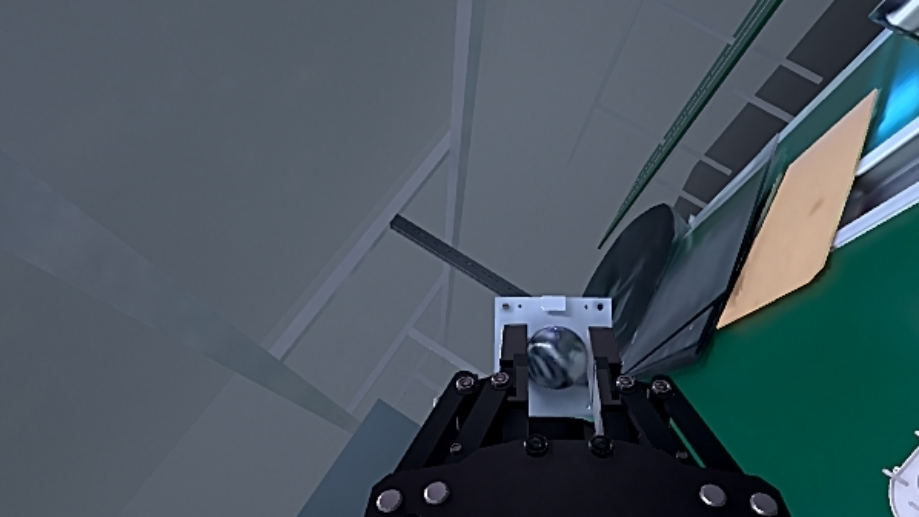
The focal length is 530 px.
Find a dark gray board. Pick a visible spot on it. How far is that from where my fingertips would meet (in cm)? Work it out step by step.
Where the fingertips would meet: at (557, 341), depth ≈ 18.3 cm
Dark gray board: at (706, 260), depth ≈ 116.5 cm
Ahead = object depth - fingertip depth = 116.5 - 18.3 = 98.2 cm
Right of the fingertips ≈ 41.4 cm
Down from the fingertips ≈ 3.9 cm
Distance = sqrt(ahead^2 + right^2 + down^2) = sqrt(98.2^2 + 41.4^2 + 3.9^2) = 106.6 cm
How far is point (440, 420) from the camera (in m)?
0.14
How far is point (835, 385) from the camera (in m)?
0.55
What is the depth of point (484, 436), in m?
0.14
